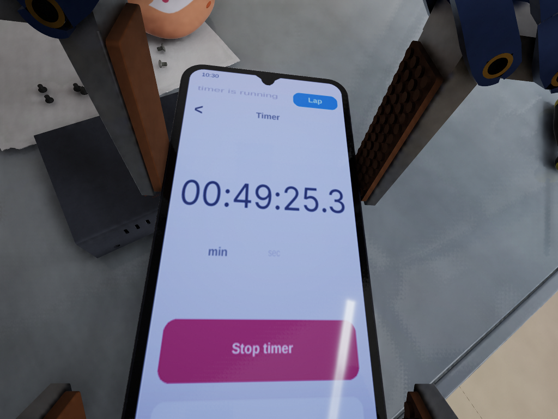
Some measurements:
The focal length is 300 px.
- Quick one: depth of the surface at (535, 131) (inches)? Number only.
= 10.5
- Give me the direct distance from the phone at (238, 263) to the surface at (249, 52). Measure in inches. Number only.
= 8.5
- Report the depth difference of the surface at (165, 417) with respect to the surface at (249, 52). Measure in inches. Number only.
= -6.8
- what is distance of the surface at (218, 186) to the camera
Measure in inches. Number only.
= 4.2
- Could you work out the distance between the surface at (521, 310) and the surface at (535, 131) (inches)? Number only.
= 6.8
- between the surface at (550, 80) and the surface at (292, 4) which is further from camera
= surface at (292, 4)
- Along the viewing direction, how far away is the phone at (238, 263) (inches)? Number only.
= 3.8
